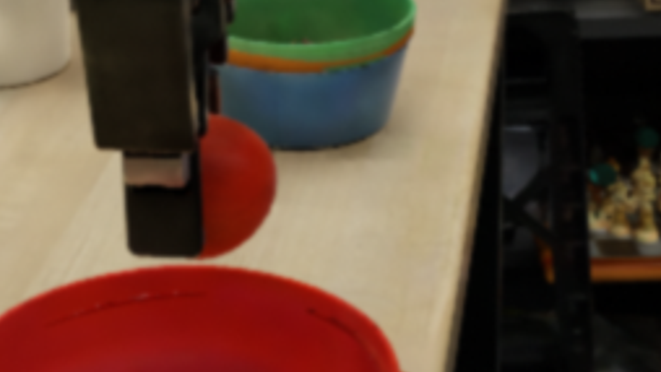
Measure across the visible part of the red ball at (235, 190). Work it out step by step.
True span ~ 3.7 cm
Edges: (227, 251), (244, 125)
Span in pixels = sqrt((244 - 227)**2 + (251 - 125)**2) = 127 px
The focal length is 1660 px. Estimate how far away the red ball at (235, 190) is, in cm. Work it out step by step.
Distance from the camera = focal length * true span / span in pixels = 1660 * 3.7 / 127 = 48.4 cm
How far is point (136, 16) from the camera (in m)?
0.41
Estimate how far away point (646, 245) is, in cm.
178.8
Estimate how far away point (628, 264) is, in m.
1.75
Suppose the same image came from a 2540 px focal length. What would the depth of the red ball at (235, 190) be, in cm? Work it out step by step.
Distance from the camera = focal length * true span / span in pixels = 2540 * 3.7 / 127 = 74.0 cm
